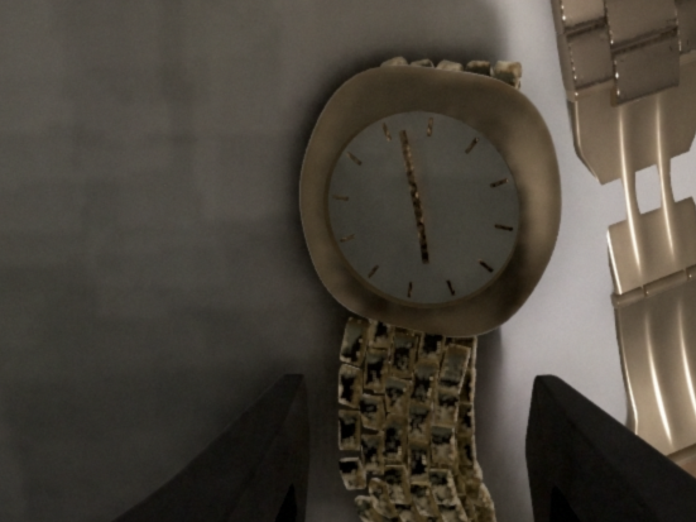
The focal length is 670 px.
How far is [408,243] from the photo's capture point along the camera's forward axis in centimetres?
8.3

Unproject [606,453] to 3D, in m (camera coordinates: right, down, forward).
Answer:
(0.025, 0.018, 0.062)

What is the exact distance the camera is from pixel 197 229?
0.09m

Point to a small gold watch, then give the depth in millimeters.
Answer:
(403, 148), 78 millimeters

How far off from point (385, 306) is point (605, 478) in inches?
1.37

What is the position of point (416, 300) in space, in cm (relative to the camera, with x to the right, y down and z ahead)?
(0.9, 0.5, 8.5)

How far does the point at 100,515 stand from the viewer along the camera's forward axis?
0.10 meters

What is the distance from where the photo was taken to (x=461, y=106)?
7.5 cm

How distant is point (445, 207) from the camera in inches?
3.13

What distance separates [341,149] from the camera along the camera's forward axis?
8.1 cm

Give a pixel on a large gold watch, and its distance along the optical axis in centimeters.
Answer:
(613, 1), 8.7 centimeters

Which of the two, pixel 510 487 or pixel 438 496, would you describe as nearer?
pixel 438 496

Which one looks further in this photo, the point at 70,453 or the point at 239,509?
the point at 70,453

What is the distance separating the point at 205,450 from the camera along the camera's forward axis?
0.07 meters

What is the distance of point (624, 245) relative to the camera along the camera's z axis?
0.337 feet

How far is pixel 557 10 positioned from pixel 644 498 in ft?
0.21

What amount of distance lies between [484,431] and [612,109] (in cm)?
5.5

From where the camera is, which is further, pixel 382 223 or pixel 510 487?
pixel 510 487

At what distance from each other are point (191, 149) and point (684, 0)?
0.07 m
